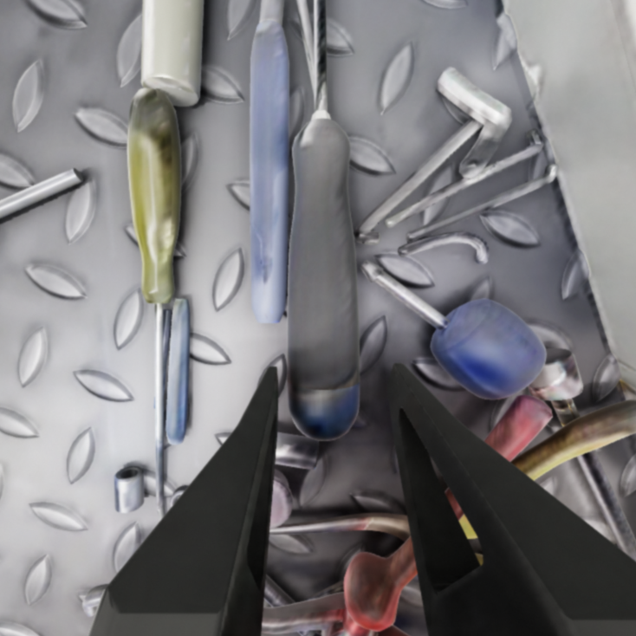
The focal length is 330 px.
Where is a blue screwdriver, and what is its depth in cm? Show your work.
Position in the image: (271, 131)
Edges: (250, 104), (289, 104)
Span in pixels = 289 − 250 = 39 px
Actual span ≈ 1.4 cm
Distance = focal length × actual span ÷ span in pixels = 330 × 1.4 ÷ 39 = 11.8 cm
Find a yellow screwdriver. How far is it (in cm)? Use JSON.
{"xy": [163, 140], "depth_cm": 11.7}
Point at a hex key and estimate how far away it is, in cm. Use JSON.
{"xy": [426, 167], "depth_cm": 12.9}
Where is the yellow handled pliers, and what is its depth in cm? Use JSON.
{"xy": [593, 424], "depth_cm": 12.4}
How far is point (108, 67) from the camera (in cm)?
13.0
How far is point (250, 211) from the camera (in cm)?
12.5
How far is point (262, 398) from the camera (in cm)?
9.7
